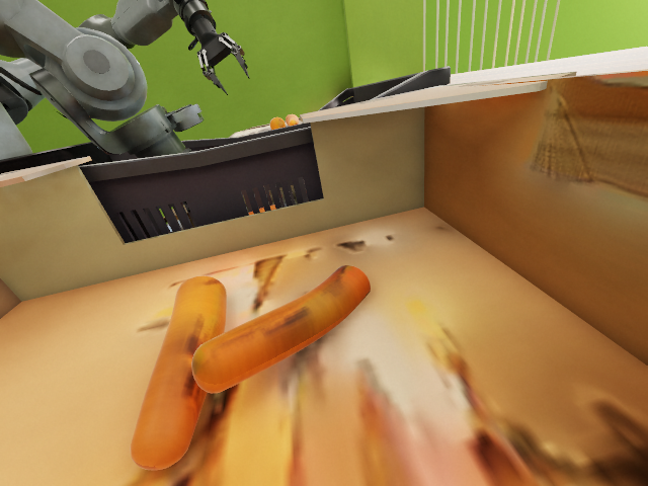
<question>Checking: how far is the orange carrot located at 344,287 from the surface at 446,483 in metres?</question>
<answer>0.115 m</answer>
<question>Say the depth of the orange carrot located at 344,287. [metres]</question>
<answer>0.199 m</answer>
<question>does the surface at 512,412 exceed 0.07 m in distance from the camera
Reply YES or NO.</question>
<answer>YES</answer>
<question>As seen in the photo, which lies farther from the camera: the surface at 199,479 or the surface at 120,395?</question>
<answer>The surface at 120,395</answer>
